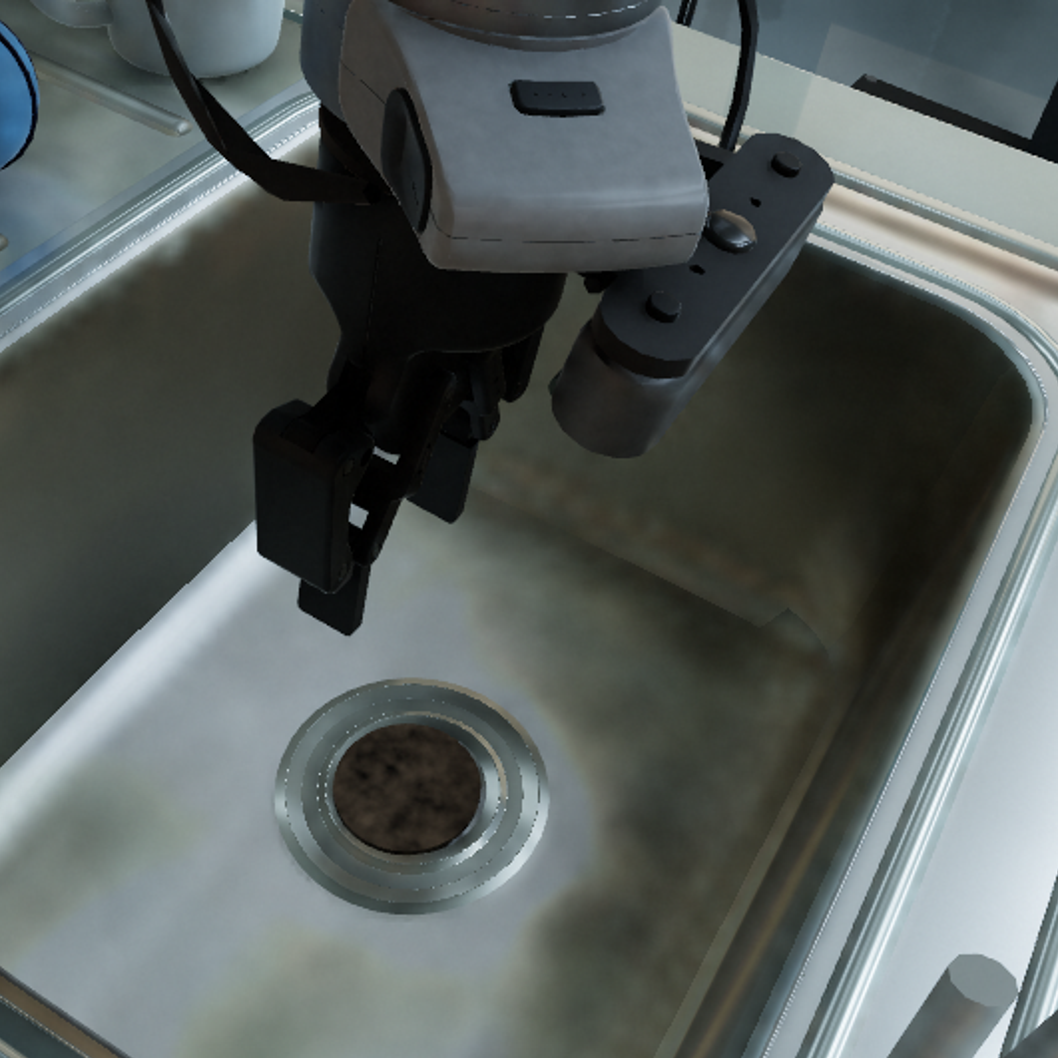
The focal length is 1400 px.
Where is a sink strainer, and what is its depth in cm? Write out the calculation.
Location: (397, 813)
Edges: (332, 789), (479, 789)
Apparent size = 479 - 332 = 147 px
Real size: about 5.7 cm
Distance = focal length * real size / apparent size = 1400 * 5.7 / 147 = 54.3 cm
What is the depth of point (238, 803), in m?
0.532
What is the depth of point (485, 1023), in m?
0.483
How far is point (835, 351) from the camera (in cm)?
53.7
